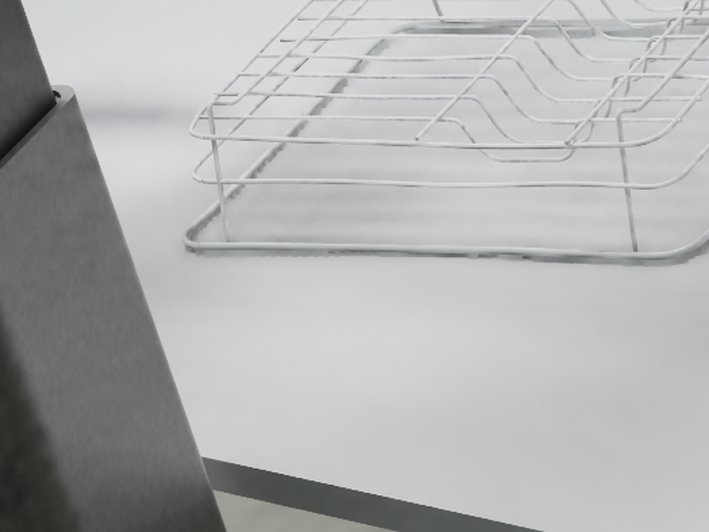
Prompt: Please compute the straight-line distance between the spot at pixel (66,4) and the white wire dish rack @ (593,121). (Unit: feet)
Response: 2.4 ft

Prompt: Please compute the straight-line distance between the spot at pixel (583,444) and the spot at pixel (245,203). (Unit: feet)
Response: 1.6 ft

Prompt: Please compute the straight-line distance between the spot at pixel (61,474) and the spot at pixel (537,46). (Unit: feet)
Response: 1.9 ft

Prompt: Please compute the straight-line distance between the spot at pixel (410,367) and the spot at pixel (548,241). (Unit: feet)
Response: 0.5 ft

